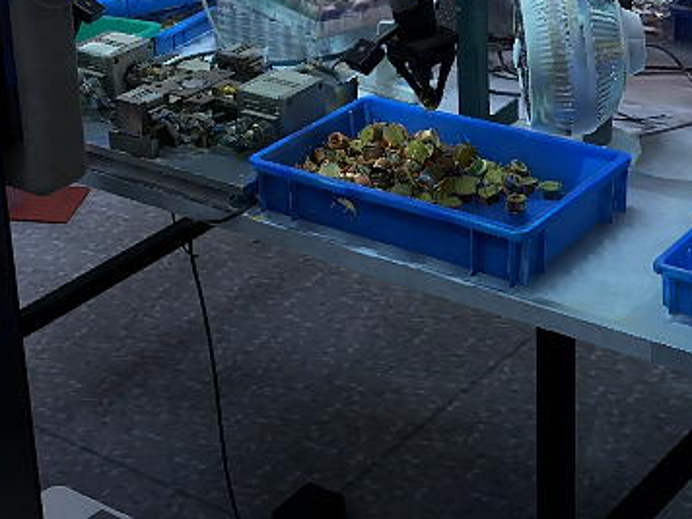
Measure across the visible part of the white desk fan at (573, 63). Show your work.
True size ~ 17.8 cm
Opposite edges: (515, 63), (644, 63)
Size in the image = 644 - 515 = 129 px
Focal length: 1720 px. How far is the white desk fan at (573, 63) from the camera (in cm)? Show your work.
Depth = focal length * true size / size in the image = 1720 * 17.8 / 129 = 237.3 cm
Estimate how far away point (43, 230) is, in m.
4.048
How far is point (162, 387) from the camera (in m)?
3.345
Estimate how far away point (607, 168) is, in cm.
224.6
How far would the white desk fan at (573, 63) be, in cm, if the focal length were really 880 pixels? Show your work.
Depth = focal length * true size / size in the image = 880 * 17.8 / 129 = 121.4 cm
